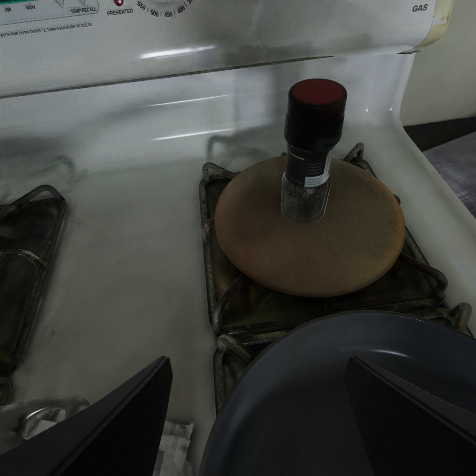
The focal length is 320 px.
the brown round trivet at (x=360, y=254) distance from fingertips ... 20.3 cm.
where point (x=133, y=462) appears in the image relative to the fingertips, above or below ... Below.
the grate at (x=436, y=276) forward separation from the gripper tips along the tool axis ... 14.1 cm.
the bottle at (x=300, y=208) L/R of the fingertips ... Right.
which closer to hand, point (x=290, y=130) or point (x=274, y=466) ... Point (x=274, y=466).
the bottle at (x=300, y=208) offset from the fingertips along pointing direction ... 18.5 cm.
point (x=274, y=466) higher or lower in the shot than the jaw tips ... Lower.
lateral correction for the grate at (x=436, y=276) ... Right by 16.3 cm.
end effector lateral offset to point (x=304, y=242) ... Right by 5.3 cm.
